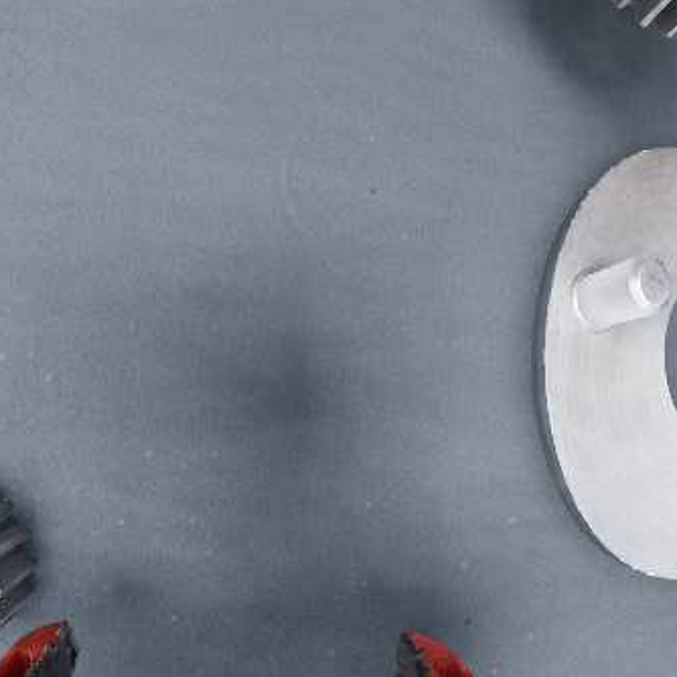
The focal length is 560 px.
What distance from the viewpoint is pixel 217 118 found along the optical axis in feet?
0.457

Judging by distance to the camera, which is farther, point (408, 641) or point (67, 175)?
point (67, 175)

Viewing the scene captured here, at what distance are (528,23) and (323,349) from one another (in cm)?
12.9

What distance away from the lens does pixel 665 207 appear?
154 mm

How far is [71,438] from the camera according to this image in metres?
0.125

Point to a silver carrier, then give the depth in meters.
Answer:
[615, 497], 0.141 meters

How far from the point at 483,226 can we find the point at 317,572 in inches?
3.95

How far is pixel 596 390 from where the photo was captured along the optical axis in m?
0.142

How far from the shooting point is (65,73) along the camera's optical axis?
13.3cm

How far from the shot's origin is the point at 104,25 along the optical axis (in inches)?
5.36

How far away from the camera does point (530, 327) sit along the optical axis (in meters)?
0.149

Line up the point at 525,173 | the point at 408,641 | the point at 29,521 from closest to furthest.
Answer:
1. the point at 408,641
2. the point at 29,521
3. the point at 525,173

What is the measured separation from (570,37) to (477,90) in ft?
0.163

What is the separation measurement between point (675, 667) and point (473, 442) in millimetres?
123

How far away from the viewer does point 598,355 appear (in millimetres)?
144

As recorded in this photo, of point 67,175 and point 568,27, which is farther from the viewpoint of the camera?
point 568,27

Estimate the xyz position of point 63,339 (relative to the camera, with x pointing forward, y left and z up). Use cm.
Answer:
(12.7, 6.7, -0.1)

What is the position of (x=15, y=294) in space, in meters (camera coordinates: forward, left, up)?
(0.126, 0.081, 0.010)
